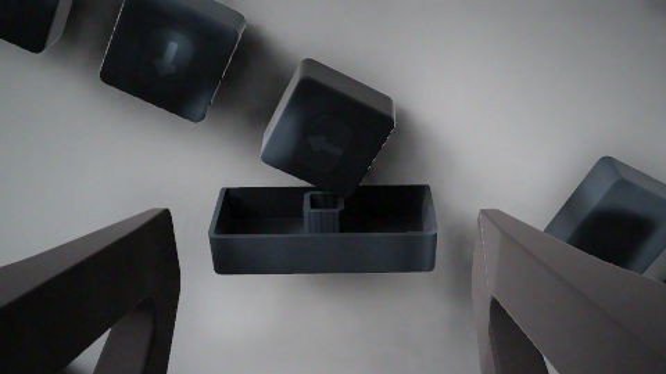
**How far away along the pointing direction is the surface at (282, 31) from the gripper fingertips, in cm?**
1.4 cm

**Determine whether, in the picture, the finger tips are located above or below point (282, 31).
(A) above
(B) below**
B

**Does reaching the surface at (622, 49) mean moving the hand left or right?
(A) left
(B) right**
B

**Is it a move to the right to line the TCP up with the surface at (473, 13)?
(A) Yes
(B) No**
A

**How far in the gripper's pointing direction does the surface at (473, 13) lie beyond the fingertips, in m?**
0.014 m

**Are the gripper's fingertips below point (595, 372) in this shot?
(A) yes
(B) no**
B

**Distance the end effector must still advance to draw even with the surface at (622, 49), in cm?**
1.5 cm

